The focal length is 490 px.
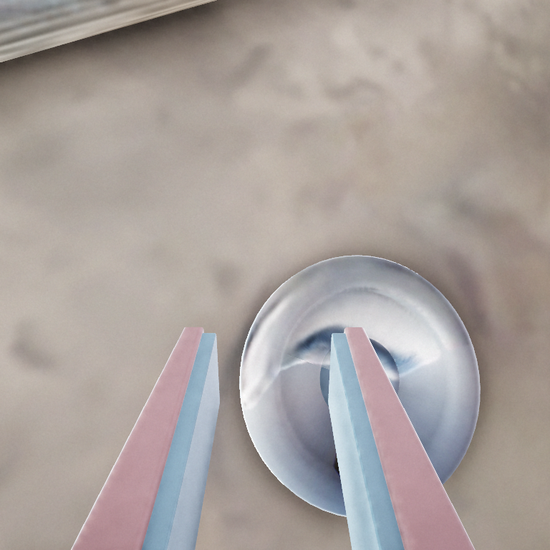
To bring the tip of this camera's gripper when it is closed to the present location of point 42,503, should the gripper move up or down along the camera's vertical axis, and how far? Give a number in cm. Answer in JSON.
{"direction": "down", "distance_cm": 4.4}

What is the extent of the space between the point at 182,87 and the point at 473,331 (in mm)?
143

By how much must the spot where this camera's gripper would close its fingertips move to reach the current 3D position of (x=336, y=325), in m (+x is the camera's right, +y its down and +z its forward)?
(0.022, -0.005, 0.057)

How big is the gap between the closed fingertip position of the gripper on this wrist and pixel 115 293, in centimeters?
7.0

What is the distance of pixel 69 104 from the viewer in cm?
16.5

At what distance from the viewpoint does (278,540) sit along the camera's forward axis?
15.6cm

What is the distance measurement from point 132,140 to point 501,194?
14.9 centimetres

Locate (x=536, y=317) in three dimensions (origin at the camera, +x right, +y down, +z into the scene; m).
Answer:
(0.105, 0.017, 0.197)

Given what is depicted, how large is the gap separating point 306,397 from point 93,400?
0.067 metres

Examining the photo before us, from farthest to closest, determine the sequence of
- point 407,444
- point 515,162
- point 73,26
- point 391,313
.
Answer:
point 515,162 > point 391,313 > point 73,26 > point 407,444

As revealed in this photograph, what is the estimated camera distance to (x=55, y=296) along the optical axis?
0.501ft

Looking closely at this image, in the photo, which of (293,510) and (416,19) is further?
(416,19)

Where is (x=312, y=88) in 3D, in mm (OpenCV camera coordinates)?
(15, -73, 191)

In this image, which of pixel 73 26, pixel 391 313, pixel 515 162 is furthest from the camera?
pixel 515 162

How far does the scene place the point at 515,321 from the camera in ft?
0.636

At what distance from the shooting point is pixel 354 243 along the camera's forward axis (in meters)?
0.182

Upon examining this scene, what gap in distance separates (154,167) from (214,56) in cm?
5.1

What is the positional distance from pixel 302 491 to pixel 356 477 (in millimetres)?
82

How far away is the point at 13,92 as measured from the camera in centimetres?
16.1

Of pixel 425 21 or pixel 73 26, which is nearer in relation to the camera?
pixel 73 26

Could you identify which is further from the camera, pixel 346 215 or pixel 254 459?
pixel 346 215

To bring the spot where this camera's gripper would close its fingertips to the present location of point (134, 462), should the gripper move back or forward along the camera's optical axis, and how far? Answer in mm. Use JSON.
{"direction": "back", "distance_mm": 40}

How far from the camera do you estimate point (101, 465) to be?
0.147 m

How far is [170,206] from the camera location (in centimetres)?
16.7

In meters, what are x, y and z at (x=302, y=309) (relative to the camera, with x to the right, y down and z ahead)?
(0.009, 0.011, 0.160)

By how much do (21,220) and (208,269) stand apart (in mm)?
61

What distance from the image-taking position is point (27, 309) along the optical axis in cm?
15.0
